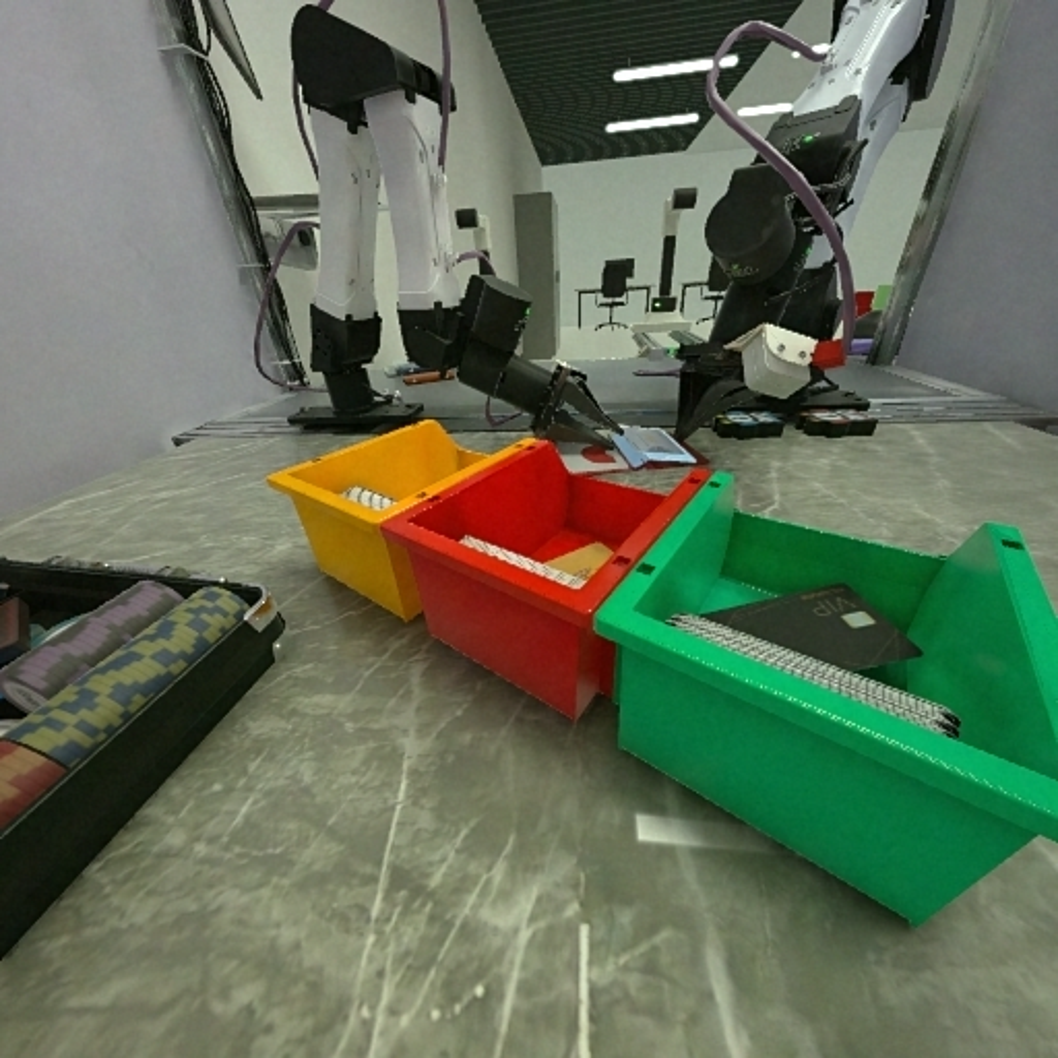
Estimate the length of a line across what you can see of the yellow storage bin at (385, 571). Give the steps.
Physical span ≈ 15.0 cm
Opposite edges: (324, 572), (429, 419)
Apparent span = √((429 - 324)² + (572 - 419)²) = 186 px
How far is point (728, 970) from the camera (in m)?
0.123
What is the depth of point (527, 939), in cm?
13.1
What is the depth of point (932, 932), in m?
0.127
